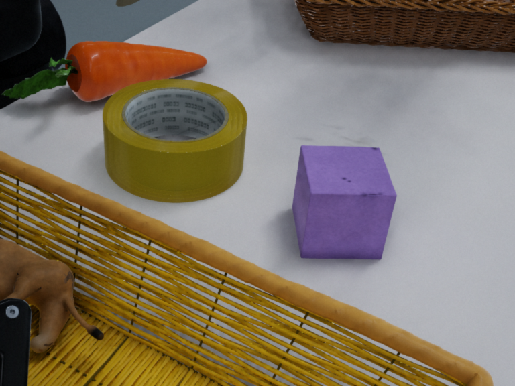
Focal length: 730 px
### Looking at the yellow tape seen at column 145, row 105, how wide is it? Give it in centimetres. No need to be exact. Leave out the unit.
11

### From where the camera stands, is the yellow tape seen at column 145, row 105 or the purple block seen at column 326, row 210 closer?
purple block

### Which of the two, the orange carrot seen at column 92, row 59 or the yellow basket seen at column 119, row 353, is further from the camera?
orange carrot

